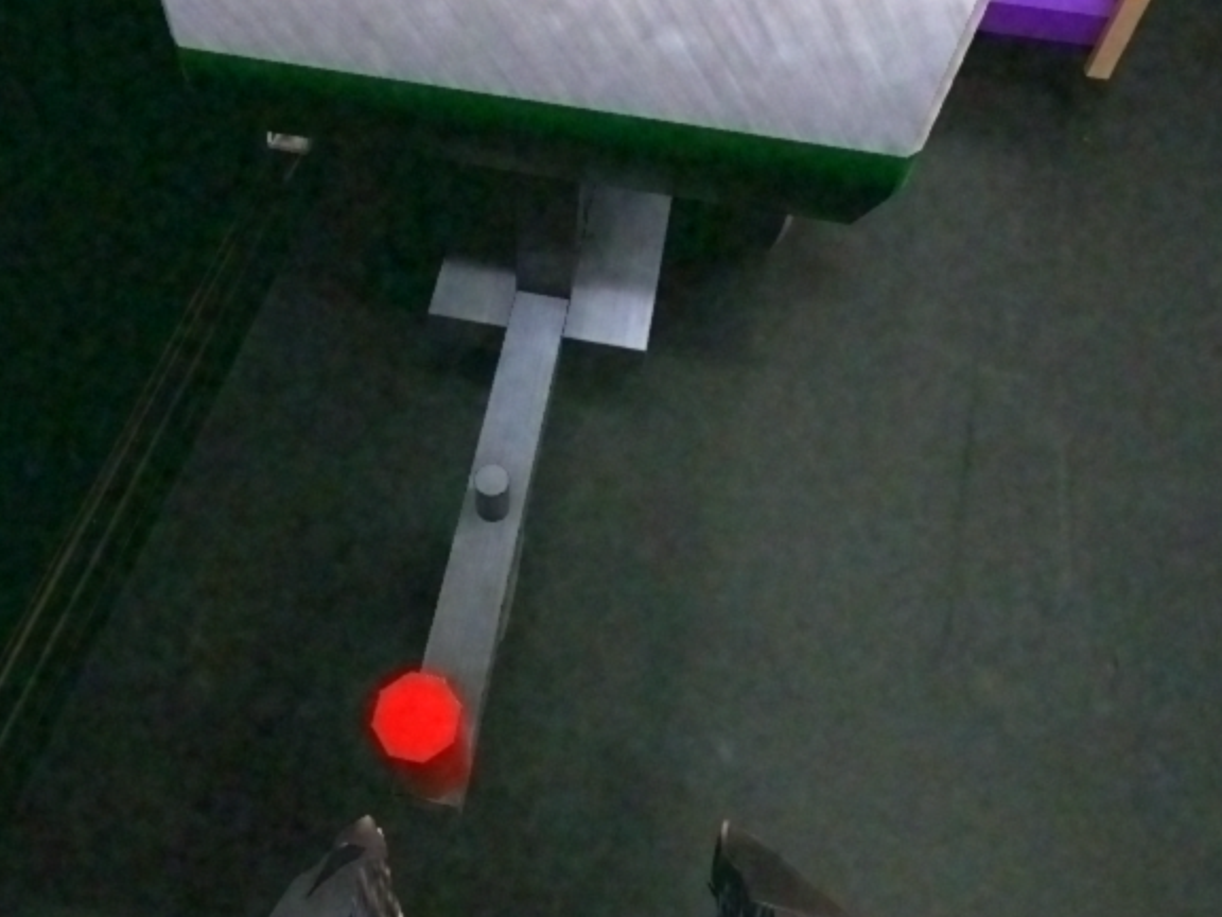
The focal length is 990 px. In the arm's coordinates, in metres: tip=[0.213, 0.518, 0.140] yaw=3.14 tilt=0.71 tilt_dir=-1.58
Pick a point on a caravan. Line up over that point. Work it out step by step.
Caravan: at (516, 79)
Going straight down, the gripper lands at: (535, 911)
Offset right in the image ≈ -0.007 m
Offset up in the image ≈ 0.147 m
Image right, in the arm's axes = (cos(yaw), sin(yaw)) = (cos(3.14), sin(3.14)) = (-1.000, 0.002)
Image up, in the arm's axes = (-sin(yaw), cos(yaw)) = (-0.002, -1.000)
Move = offset right × image right + offset up × image up = -0.007 × (-1.000, 0.002) + 0.147 × (-0.002, -1.000) = (0.007, -0.147) m
New position = tip + move = (0.213, 0.518) + (0.007, -0.147) = (0.220, 0.371) m
Length of the move = √(0.007² + (-0.147)²) = 0.147 m
Lined up already (within 0.02 m)? 0.147 ≥ 0.02, so no
